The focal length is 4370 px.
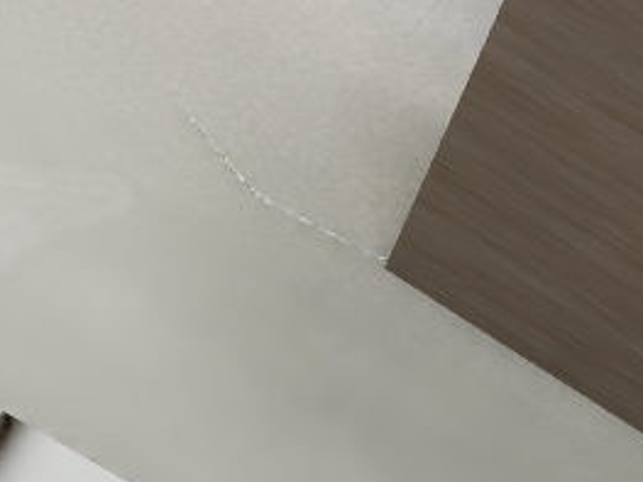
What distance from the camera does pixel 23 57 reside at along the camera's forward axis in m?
4.801

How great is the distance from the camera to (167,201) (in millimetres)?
4713

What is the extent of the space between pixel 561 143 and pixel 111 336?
509 mm

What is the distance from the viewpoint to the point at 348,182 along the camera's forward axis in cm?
482.0

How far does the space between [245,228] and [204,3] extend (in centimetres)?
34.7

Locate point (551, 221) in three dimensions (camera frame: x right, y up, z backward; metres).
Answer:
(0.242, 0.021, -4.591)

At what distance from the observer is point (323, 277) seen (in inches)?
185.25

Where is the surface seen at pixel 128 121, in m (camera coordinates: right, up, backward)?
(-0.211, 0.131, -4.782)

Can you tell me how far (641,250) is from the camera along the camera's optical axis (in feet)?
14.936

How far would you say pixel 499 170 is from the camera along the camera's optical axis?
15.053ft

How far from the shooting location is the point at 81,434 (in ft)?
14.582

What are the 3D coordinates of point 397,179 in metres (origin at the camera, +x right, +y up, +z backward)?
(0.084, 0.068, -4.847)

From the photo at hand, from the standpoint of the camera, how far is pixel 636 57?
442.1 centimetres

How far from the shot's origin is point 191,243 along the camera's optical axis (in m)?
4.681
